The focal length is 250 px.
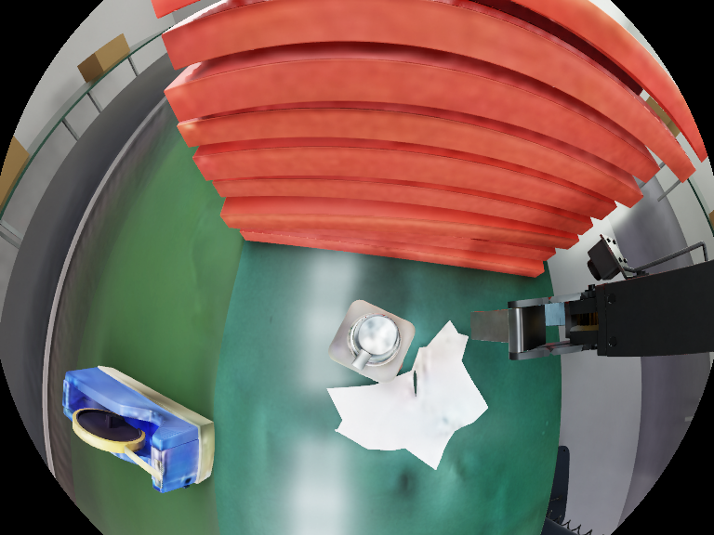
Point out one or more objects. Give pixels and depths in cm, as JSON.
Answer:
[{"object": "yellow tape roll", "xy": [121, 431], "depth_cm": 14.5}, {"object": "white cloth", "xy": [385, 412], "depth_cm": 22.7}, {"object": "board", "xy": [300, 22], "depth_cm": 6.5}, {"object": "alcohol pump bottle", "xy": [379, 372], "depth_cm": 17.4}, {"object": "blue tape dispenser", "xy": [112, 390], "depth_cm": 16.3}]

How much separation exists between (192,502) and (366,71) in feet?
1.44

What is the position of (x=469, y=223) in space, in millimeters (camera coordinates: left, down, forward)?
(-102, -40, 213)

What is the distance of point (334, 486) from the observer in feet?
0.64

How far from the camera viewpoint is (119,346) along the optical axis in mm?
237

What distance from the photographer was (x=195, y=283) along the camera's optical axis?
0.919ft

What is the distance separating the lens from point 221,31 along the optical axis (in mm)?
62

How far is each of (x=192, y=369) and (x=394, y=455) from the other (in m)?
0.25

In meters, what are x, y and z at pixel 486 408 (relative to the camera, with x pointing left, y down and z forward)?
(-0.145, 0.157, 0.228)

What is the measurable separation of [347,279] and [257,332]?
0.390 ft

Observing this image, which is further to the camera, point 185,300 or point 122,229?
point 122,229

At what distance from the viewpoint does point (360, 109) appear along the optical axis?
120 mm

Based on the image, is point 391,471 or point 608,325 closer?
point 608,325

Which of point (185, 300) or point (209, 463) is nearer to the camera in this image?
point (209, 463)

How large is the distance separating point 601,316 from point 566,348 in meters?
0.03

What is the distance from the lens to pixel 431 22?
0.06 meters

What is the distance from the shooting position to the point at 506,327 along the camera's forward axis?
15.6cm

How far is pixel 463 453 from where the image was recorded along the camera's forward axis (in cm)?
21.1
